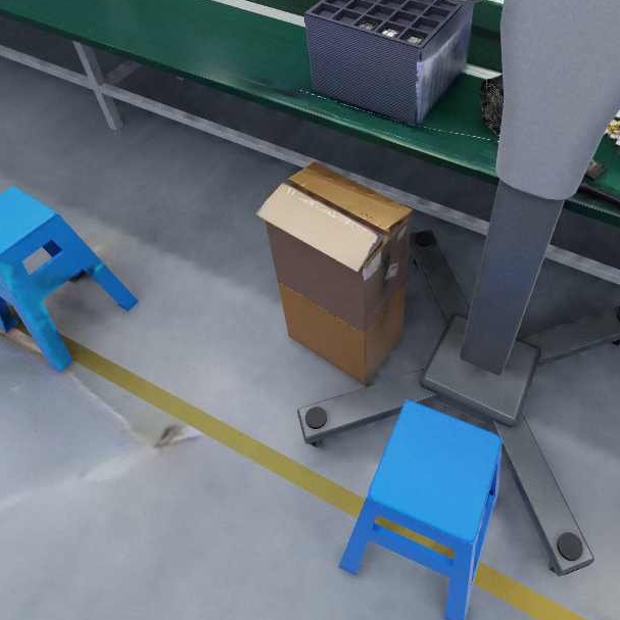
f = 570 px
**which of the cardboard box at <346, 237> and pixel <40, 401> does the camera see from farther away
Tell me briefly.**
Looks like pixel <40, 401>.

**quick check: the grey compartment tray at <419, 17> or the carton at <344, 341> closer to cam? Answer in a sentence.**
That's the grey compartment tray.

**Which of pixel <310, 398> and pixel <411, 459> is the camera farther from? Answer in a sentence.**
Pixel <310, 398> sits farther back.

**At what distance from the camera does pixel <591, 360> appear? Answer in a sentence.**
The depth is 5.6 feet.

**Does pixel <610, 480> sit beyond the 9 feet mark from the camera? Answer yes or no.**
no

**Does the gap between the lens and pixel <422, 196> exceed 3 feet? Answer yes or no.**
yes

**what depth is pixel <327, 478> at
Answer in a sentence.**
Pixel <327, 478> sits about 5.3 feet away.

